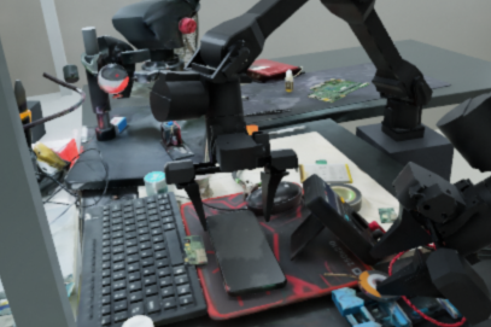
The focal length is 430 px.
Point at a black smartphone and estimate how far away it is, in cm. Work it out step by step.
Location: (257, 261)
Endpoints: (216, 260), (270, 244)
Span in the image = sqrt((270 - 216)^2 + (260 - 244)^2) = 56 px
True span ≈ 7.8 cm
Distance from the camera = focal length * true span / span in the image = 430 * 7.8 / 56 = 59.9 cm
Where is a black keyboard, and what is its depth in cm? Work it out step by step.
Location: (151, 275)
Endpoints: (79, 277), (184, 252)
Span in the image = sqrt((184 - 79)^2 + (277 - 252)^2) = 108 px
True span ≈ 14.3 cm
Distance from the camera = focal length * true span / span in the image = 430 * 14.3 / 108 = 56.9 cm
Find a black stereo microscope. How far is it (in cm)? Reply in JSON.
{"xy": [147, 18], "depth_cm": 90.3}
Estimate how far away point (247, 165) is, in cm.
54.3
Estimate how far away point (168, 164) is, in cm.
58.3
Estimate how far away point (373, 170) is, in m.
0.81
